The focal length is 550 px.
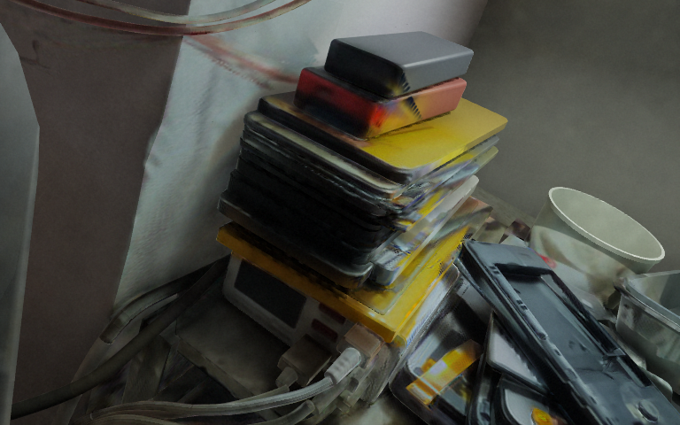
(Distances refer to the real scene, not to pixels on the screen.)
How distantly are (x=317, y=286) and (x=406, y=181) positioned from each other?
0.058 m

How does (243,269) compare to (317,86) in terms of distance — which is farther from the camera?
(243,269)

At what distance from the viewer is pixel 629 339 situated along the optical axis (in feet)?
1.055

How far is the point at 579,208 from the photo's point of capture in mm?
419

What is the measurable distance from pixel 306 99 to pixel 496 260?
0.467 feet

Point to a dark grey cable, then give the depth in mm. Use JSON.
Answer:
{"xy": [113, 364], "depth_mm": 225}

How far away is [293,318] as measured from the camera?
25.5 centimetres

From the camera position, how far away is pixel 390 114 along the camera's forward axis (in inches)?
9.18

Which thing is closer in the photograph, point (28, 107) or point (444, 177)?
point (28, 107)

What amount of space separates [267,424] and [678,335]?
0.752 ft

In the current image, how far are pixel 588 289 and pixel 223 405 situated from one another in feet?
0.854

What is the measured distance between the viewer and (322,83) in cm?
22.4

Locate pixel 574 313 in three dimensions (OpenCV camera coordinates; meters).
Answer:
(0.129, 0.056, 0.304)

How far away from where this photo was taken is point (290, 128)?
229 millimetres

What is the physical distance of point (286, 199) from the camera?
0.234 m

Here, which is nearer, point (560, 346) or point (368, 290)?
point (368, 290)

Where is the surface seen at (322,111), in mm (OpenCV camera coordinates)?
(-7, -42, 228)

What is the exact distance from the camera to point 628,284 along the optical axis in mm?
317
